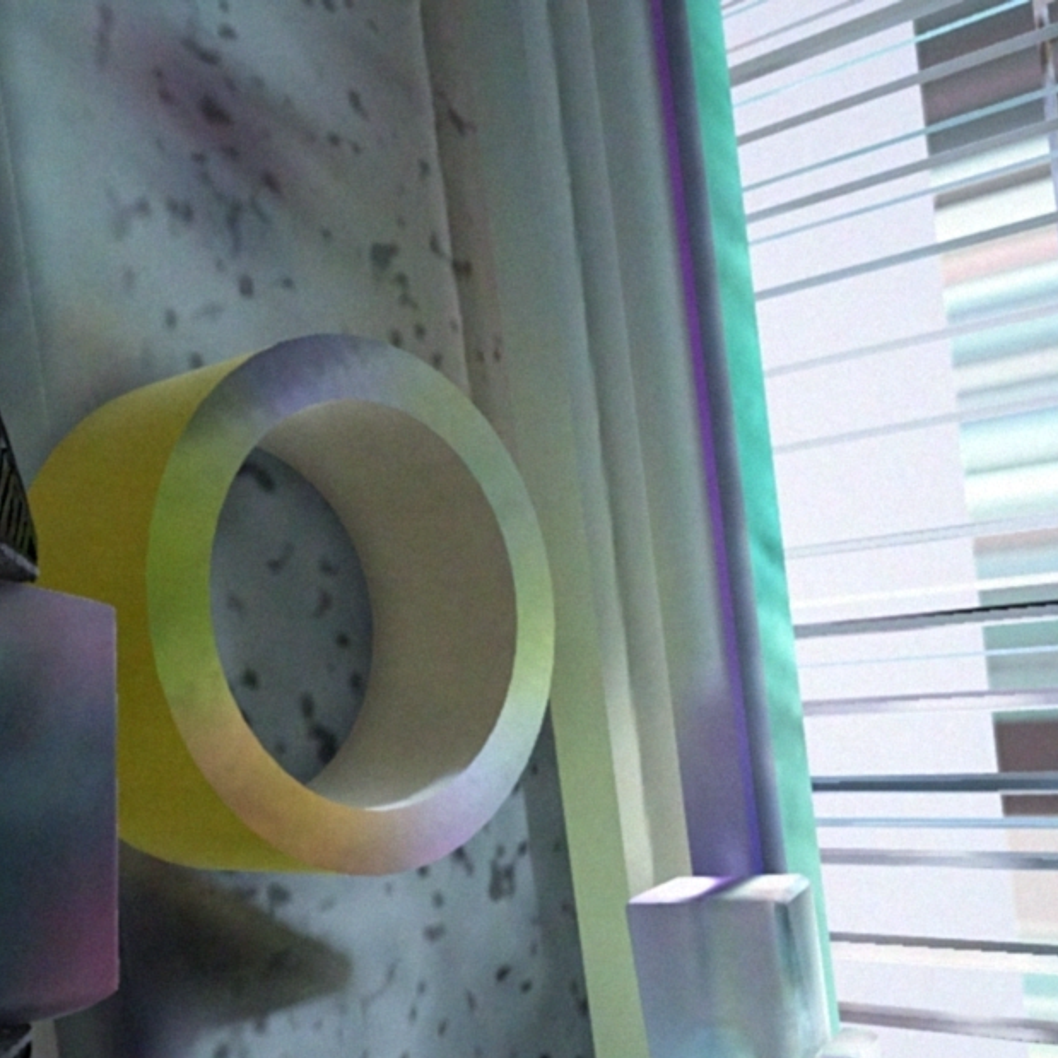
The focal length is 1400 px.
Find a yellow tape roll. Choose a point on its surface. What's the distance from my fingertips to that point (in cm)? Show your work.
Where the fingertips would meet: at (19, 799), depth ~ 19.2 cm
Yellow tape roll: at (178, 776), depth ~ 23.1 cm
Forward = object depth - fingertip depth = 23.1 - 19.2 = 3.9 cm
Right of the fingertips ~ 1.0 cm
Down from the fingertips ~ 0.0 cm
Distance = sqrt(forward**2 + right**2 + down**2) = sqrt(3.9**2 + 1.0**2 + 0.0**2) = 4.0 cm
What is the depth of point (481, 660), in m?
0.293
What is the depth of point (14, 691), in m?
0.184
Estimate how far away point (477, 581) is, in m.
0.295
